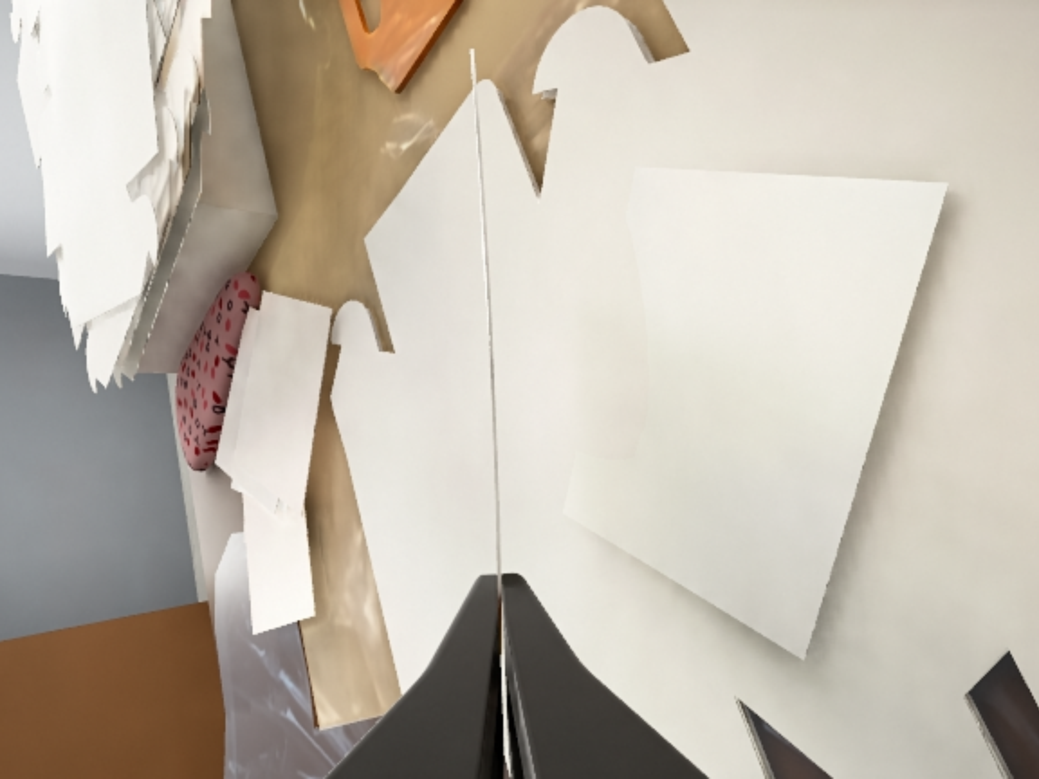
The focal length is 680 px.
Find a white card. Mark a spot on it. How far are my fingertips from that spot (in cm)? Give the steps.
Where the fingertips would meet: at (500, 604), depth ≈ 11.1 cm
White card: at (783, 458), depth ≈ 18.0 cm
Forward = object depth - fingertip depth = 18.0 - 11.1 = 6.9 cm
Right of the fingertips ≈ 7.4 cm
Down from the fingertips ≈ -1.7 cm
Straight-line distance = √(forward² + right² + down²) = √(6.9² + 7.4² + (-1.7)²) = 10.3 cm
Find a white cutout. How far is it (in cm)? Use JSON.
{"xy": [74, 51], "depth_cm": 46.5}
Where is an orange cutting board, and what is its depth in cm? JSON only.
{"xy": [381, 47], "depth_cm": 34.2}
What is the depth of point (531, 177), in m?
0.261
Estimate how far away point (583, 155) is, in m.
0.236
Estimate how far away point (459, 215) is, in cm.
29.1
